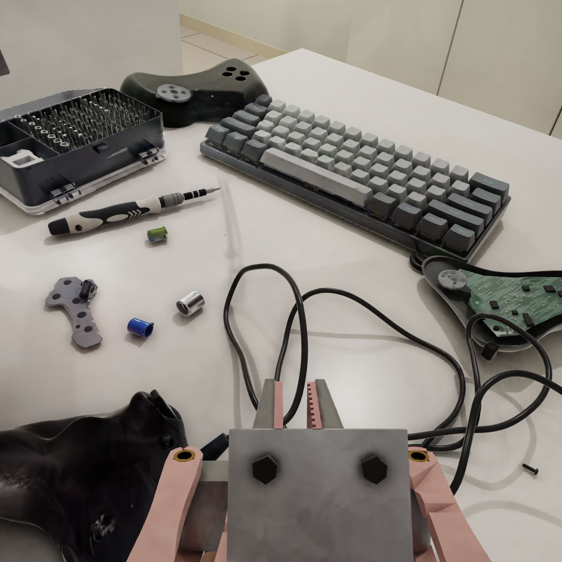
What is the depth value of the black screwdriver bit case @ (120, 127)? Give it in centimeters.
approx. 49.8 cm
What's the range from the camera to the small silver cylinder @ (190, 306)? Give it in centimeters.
approx. 36.4 cm
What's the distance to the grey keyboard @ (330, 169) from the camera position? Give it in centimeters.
approx. 49.2 cm
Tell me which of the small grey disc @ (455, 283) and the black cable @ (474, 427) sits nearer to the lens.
the black cable
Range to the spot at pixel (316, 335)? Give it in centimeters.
approx. 36.6 cm
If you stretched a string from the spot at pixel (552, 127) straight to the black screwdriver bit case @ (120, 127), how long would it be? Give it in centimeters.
approx. 154.3 cm
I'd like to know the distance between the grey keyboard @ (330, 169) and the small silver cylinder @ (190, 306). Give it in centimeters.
approx. 21.1 cm
